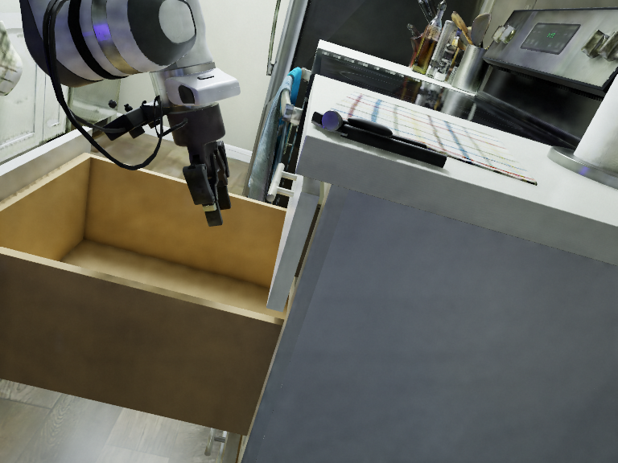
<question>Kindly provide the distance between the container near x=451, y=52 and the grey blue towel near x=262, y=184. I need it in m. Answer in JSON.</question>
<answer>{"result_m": 1.01}</answer>
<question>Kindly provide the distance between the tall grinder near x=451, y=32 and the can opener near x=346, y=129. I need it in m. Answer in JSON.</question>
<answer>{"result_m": 1.52}</answer>
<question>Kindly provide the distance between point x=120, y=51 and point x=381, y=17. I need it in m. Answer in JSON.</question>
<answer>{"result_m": 1.82}</answer>
